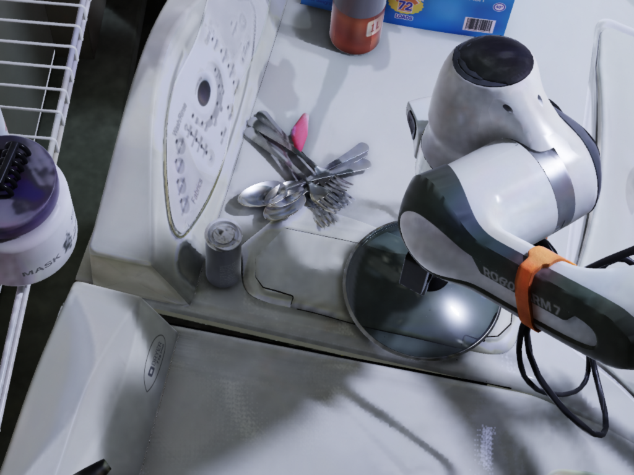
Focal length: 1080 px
* **lens-to-surface at (x=442, y=357) distance:** 1.23 m.
* **farther of the black hair clip at (x=12, y=151) and the surface at (x=140, y=31):** The surface at (x=140, y=31).
* **direct distance the black hair clip at (x=12, y=151)–the pink utensil at (x=301, y=126):** 0.57 m.
* **measured distance the surface at (x=140, y=31) to the dark cylindrical container at (x=226, y=267):** 1.56 m.
